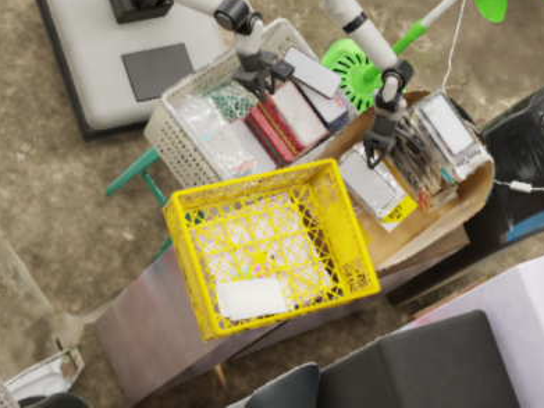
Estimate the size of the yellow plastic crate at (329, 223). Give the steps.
True size ≈ 40.4 cm
Opposite edges: (180, 269), (357, 222)
Size in the image = √((357 − 180)² + (269 − 222)²) = 183 px
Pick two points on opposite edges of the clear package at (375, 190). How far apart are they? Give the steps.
True size ≈ 21.0 cm
Opposite edges: (343, 157), (403, 218)
Size in the image = √((403 − 343)² + (218 − 157)²) = 86 px
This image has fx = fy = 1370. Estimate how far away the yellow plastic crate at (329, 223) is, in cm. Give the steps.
Distance = focal length × true size / size in the image = 1370 × 40.4 / 183 = 302.4 cm
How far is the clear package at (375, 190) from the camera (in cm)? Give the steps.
Distance = focal length × true size / size in the image = 1370 × 21.0 / 86 = 334.5 cm
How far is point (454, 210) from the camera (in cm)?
346.6
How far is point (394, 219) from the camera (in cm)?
337.7
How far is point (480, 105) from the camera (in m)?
4.556
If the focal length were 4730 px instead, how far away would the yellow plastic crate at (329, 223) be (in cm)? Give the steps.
Distance = focal length × true size / size in the image = 4730 × 40.4 / 183 = 1044.2 cm
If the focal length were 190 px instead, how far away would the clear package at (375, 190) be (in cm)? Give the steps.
Distance = focal length × true size / size in the image = 190 × 21.0 / 86 = 46.4 cm
